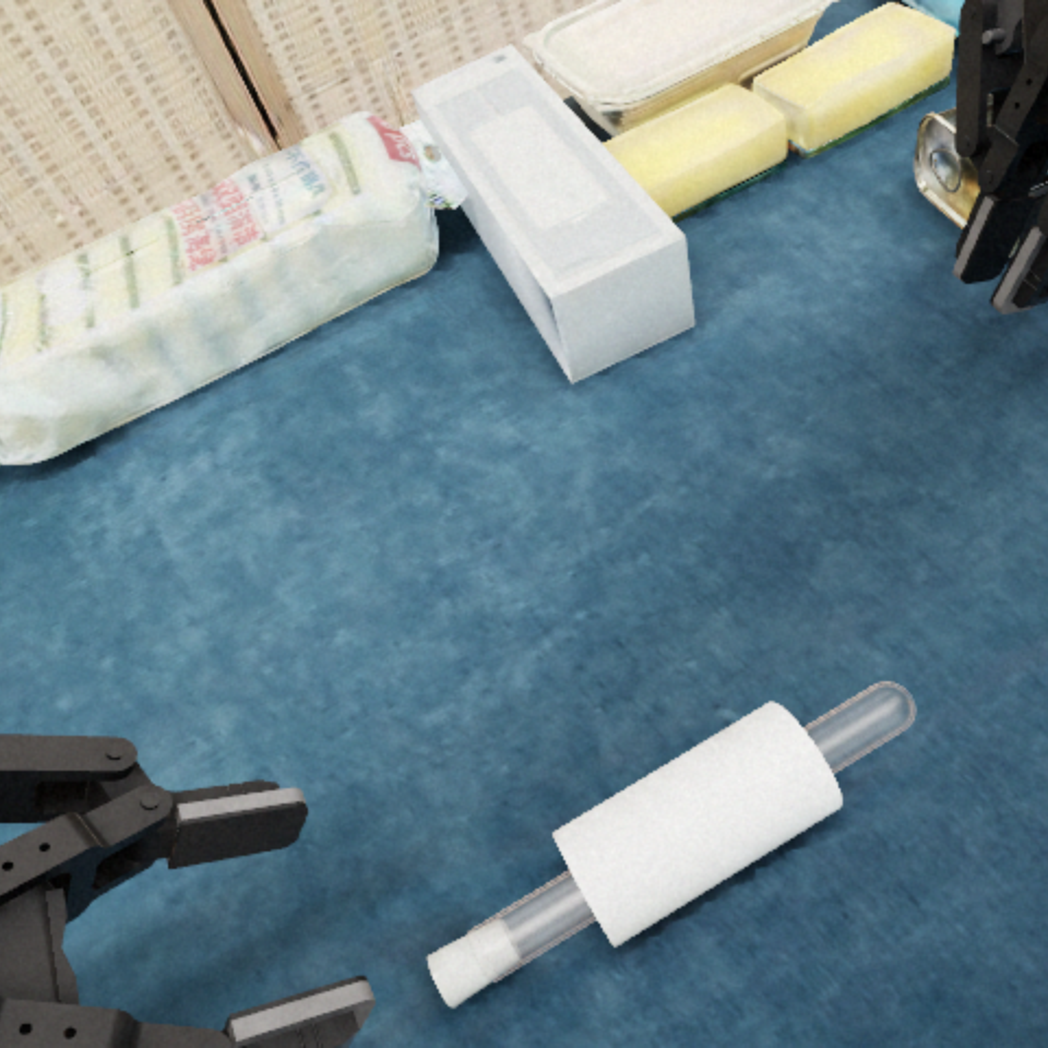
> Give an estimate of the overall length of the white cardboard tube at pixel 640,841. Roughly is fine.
4in.
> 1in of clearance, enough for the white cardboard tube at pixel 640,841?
Nope.
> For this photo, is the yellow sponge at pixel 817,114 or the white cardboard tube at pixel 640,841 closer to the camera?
The white cardboard tube.
